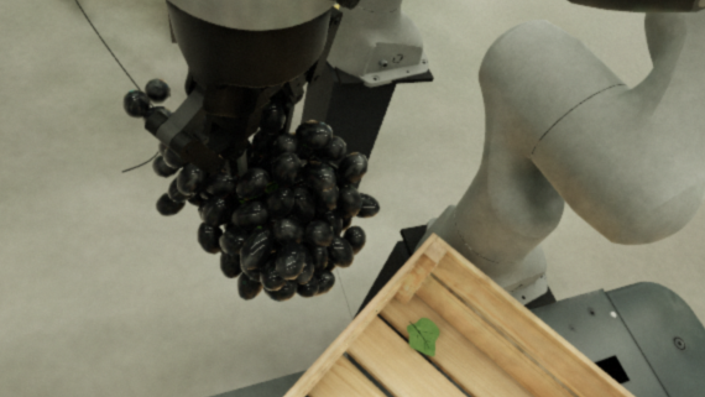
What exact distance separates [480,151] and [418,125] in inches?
8.80

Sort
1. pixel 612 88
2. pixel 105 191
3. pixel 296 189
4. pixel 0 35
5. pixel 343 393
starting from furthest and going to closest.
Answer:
pixel 0 35, pixel 105 191, pixel 343 393, pixel 612 88, pixel 296 189

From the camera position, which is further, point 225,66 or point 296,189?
point 296,189

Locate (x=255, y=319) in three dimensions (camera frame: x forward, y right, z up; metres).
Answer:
(1.115, -0.224, -0.280)

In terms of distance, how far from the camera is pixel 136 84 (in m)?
1.432

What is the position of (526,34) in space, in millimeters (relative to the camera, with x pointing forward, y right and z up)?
(464, 171, 162)

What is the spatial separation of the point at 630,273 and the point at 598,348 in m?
0.842

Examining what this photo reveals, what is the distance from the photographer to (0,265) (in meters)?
1.070

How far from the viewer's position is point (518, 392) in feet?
2.110

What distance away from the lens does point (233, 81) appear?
0.724 feet

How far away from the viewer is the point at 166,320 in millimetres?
1074

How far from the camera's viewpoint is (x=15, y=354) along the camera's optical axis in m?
0.979

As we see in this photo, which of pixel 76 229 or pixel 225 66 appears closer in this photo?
pixel 225 66

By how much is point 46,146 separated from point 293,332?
810 mm

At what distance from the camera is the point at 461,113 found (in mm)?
1670

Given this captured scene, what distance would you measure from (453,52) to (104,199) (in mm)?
1340

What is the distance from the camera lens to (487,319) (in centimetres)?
62.5
